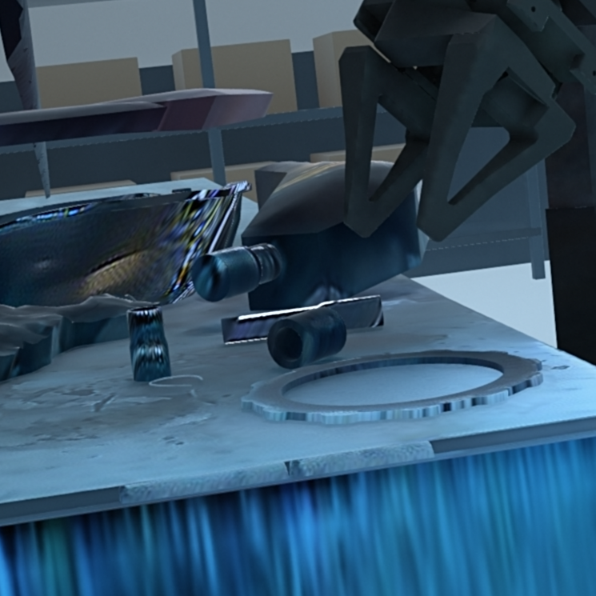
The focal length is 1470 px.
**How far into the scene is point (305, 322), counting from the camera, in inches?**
26.2 in

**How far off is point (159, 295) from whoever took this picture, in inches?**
36.4 in

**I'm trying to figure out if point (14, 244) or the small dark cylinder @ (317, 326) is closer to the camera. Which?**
the small dark cylinder @ (317, 326)

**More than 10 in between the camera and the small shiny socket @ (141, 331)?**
yep

